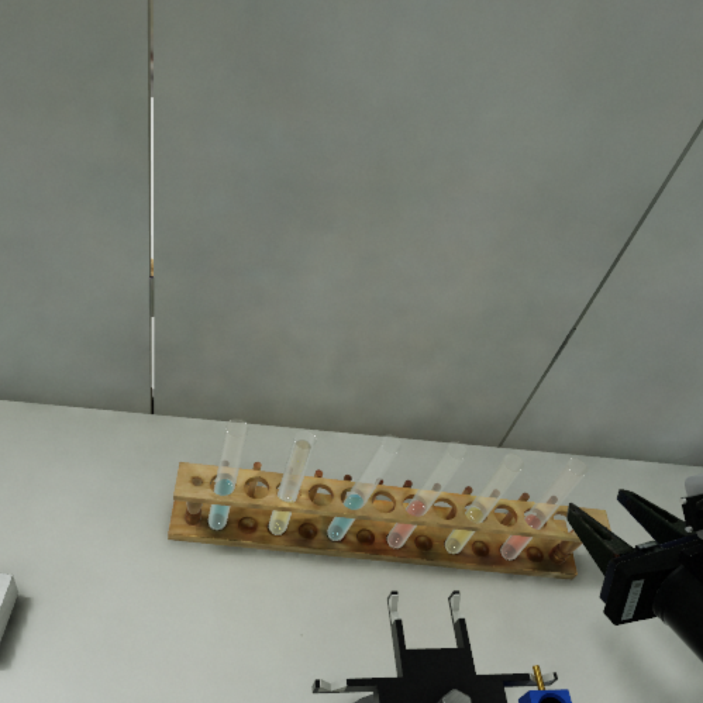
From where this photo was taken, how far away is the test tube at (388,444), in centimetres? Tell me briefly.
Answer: Close to 58.8cm.
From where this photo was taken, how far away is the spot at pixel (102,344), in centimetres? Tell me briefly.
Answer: Close to 69.1cm.
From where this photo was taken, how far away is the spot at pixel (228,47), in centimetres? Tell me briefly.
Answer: Close to 47.9cm.
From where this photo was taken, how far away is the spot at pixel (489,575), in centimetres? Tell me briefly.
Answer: Close to 72.2cm.
